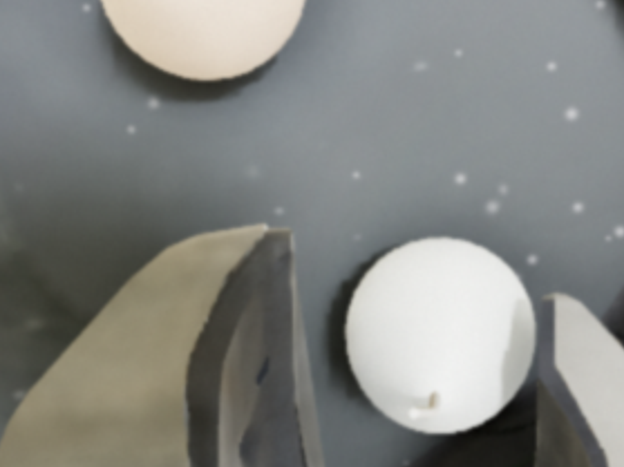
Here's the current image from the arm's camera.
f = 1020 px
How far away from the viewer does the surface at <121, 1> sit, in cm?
It's roughly 11.1 cm from the lens.
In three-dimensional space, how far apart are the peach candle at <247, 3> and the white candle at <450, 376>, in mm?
roughly 47 mm
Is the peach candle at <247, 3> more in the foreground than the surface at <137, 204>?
yes
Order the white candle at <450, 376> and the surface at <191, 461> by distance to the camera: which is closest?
It looks like the surface at <191, 461> is nearer.
